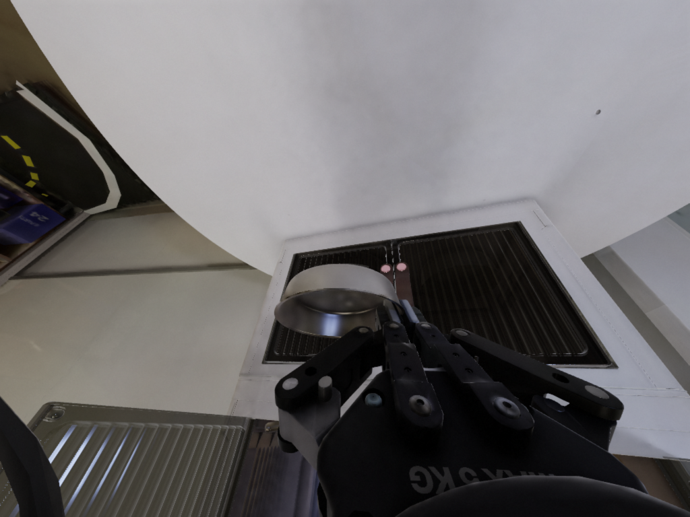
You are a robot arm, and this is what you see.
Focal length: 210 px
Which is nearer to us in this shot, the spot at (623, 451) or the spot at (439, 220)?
spot at (623, 451)
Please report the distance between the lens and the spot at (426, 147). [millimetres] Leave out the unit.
293
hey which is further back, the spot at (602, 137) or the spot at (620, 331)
spot at (602, 137)
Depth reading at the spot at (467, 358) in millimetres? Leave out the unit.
87
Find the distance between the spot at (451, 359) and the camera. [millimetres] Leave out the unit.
86
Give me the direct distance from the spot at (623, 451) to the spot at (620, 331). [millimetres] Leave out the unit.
107
